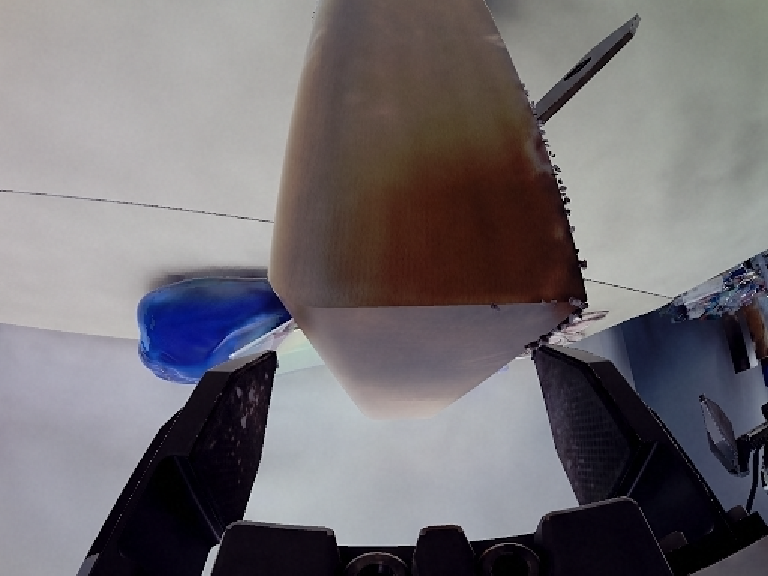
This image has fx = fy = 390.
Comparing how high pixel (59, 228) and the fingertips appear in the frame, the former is higher.
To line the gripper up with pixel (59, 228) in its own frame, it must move 0.7 centimetres up.
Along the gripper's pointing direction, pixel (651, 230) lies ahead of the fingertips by 28.7 centimetres.
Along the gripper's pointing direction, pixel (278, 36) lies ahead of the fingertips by 10.5 centimetres.
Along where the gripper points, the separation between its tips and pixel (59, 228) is 17.3 centimetres.
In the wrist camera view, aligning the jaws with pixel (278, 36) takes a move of 5.7 centimetres left and 11.2 centimetres up.
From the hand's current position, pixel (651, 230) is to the right.
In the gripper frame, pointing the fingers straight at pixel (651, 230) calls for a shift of 30.2 centimetres right and 2.5 centimetres down.
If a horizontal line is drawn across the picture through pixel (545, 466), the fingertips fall above it.
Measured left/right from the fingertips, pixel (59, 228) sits 29.7 centimetres left.
